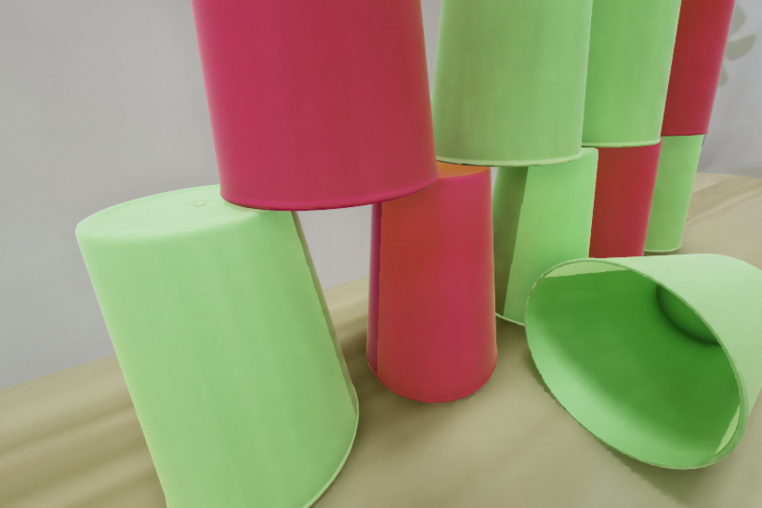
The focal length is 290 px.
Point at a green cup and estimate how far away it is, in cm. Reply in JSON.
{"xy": [606, 344], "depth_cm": 12.6}
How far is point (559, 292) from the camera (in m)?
0.119
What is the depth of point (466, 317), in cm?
10.0
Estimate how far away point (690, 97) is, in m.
0.154
